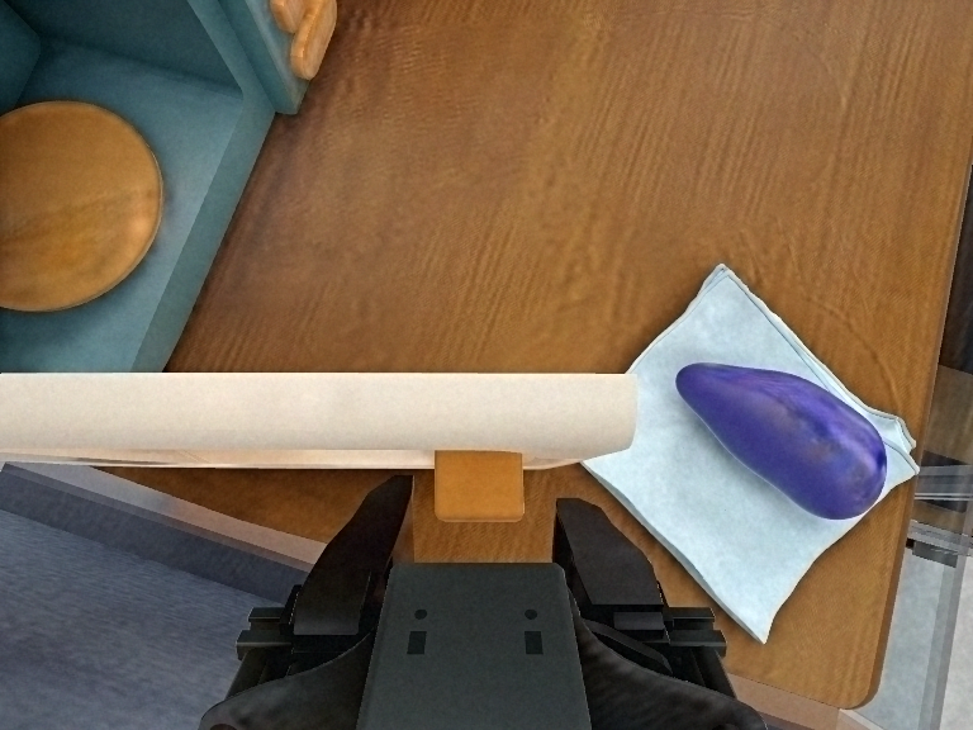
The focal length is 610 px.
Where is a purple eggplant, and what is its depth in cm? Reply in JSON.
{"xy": [836, 472], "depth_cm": 19.9}
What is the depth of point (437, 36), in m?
0.287
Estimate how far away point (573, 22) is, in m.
0.289
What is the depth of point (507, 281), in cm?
26.4
